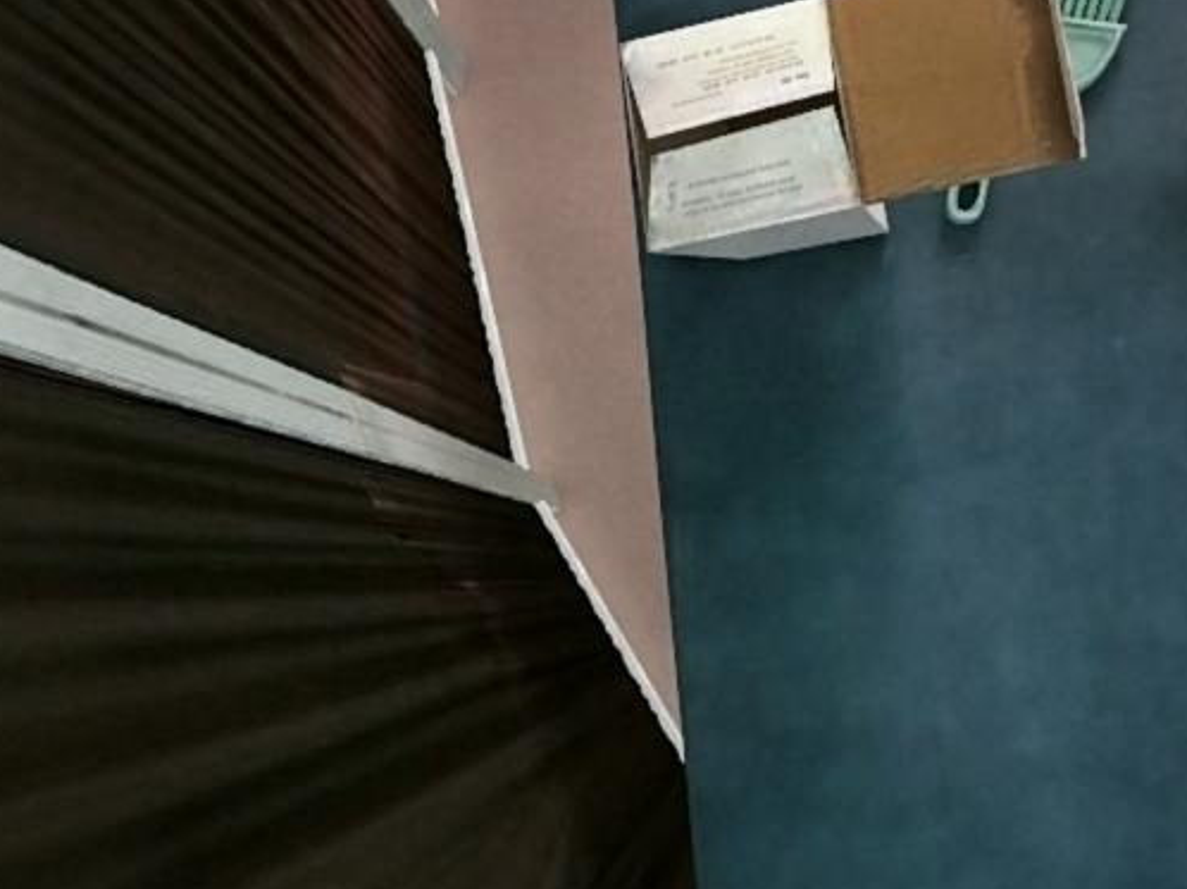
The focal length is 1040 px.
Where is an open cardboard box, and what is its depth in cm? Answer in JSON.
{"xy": [947, 56], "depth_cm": 47.5}
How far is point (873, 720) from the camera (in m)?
0.571
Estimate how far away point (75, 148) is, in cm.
53.1
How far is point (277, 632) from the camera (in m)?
0.497
